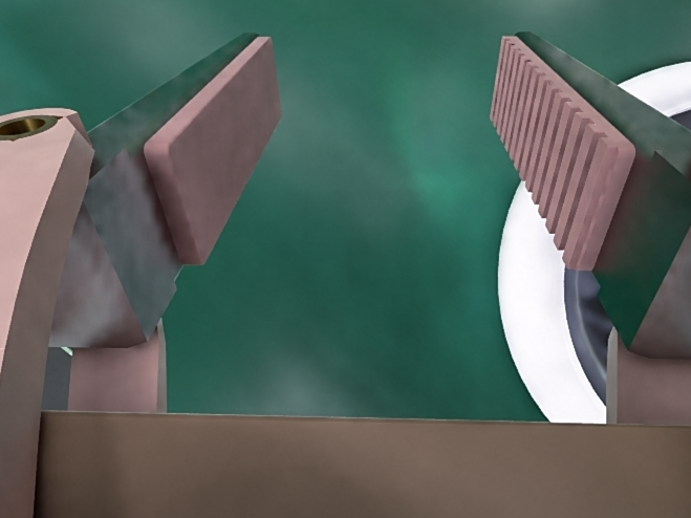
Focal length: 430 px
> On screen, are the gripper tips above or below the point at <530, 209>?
above
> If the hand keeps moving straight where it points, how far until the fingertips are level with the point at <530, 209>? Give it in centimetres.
3.2
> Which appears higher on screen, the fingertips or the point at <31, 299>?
the fingertips
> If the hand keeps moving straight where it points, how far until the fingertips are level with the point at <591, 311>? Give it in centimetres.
1.5
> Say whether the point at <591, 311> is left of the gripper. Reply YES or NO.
NO
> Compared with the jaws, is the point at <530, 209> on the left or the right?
right
